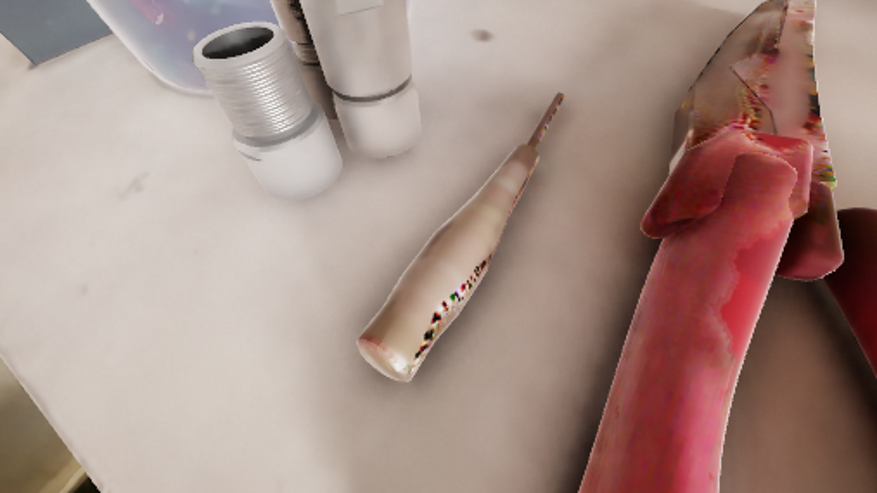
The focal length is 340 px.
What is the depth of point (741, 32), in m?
0.12
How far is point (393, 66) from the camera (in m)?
0.09
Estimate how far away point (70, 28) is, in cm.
18.9
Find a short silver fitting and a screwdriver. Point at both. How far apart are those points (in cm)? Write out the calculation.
Short silver fitting: at (263, 70), depth ≈ 7.7 cm
Screwdriver: at (395, 350), depth ≈ 6.0 cm
Difference in the image plane ≈ 6.6 cm
Depth difference = 7.7 − 6.0 = 1.7 cm
Distance = √(difference in the image plane² + depth difference²) = √(6.6² + 1.7²) = 6.8 cm
